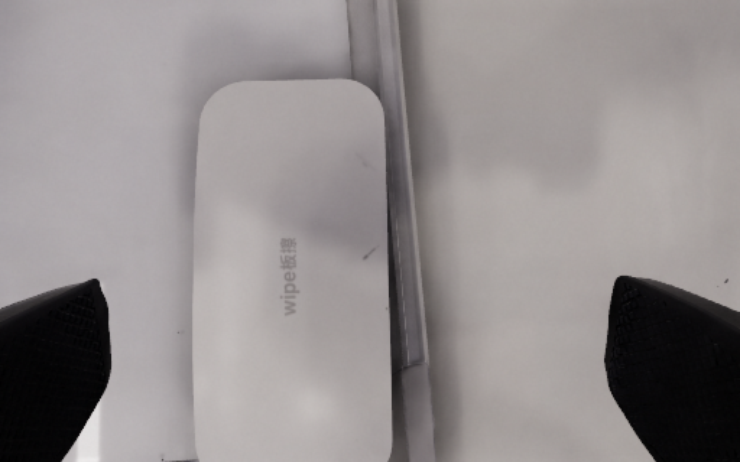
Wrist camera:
From the camera, how far is the white eraser at pixel (305, 256) in centimetres? -> Roughly 14.0 cm.
Distance of the point at (640, 279) from camera < 20 cm? -> Yes.
How far into the scene is the point at (165, 31), counting from the camera in centimetres? -> Roughly 18.0 cm.
How far does the camera sit from the point at (737, 253) in centimetres? -> Roughly 18.4 cm.
For the point at (45, 221) and the point at (324, 448), whose distance to the camera is larger? -> The point at (45, 221).
Please verify whether the lens is less than 30 cm from the point at (642, 117). -> Yes.
What's the 3D distance the point at (324, 448) to the white eraser at pixel (305, 256) in centimetres? -> Roughly 5.8 cm.
